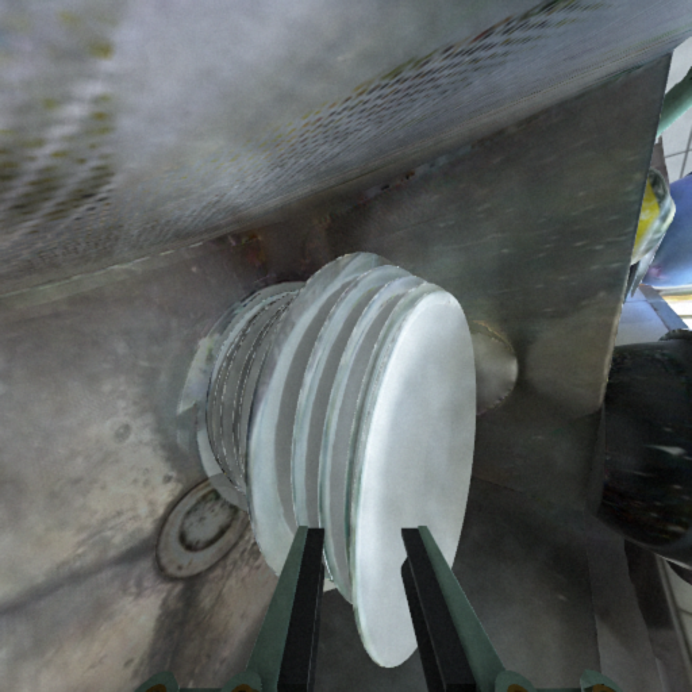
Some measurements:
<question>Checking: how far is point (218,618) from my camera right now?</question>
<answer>around 25.7 cm</answer>
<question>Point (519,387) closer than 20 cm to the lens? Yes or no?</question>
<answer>no</answer>
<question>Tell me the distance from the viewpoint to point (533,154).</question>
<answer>around 19.9 cm</answer>
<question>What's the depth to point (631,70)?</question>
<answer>around 15.6 cm</answer>
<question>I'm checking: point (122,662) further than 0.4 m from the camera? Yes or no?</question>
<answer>no</answer>
